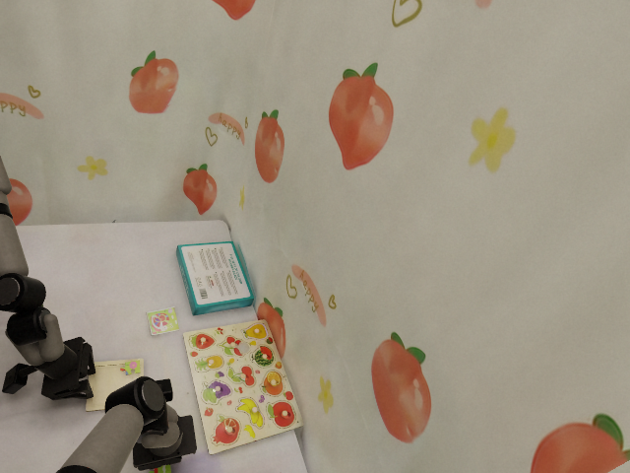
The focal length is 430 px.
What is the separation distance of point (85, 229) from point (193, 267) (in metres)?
0.321

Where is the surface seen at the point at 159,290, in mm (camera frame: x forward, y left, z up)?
(1104, 395, -137)

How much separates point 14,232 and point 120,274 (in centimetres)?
34.5

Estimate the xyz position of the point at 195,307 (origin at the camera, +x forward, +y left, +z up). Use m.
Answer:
(1.063, 0.293, -0.175)

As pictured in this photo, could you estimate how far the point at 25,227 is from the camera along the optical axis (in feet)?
3.697

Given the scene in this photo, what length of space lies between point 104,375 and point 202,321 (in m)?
0.243

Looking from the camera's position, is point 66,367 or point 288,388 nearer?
point 66,367

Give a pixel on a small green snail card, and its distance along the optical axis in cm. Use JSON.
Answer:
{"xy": [162, 317], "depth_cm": 104.9}

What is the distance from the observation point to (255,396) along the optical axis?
3.176ft

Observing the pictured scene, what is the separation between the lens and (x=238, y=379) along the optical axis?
985mm

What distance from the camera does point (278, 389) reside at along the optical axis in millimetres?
995

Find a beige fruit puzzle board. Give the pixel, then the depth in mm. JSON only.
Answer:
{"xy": [213, 410], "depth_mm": 921}

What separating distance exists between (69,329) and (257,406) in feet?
1.483

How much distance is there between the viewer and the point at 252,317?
3.683 ft

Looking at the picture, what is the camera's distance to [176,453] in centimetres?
73.8

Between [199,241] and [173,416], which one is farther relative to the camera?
[199,241]

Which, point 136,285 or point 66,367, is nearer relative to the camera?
point 66,367

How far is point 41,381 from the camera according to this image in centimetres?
87.4

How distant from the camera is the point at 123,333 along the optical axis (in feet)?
3.263
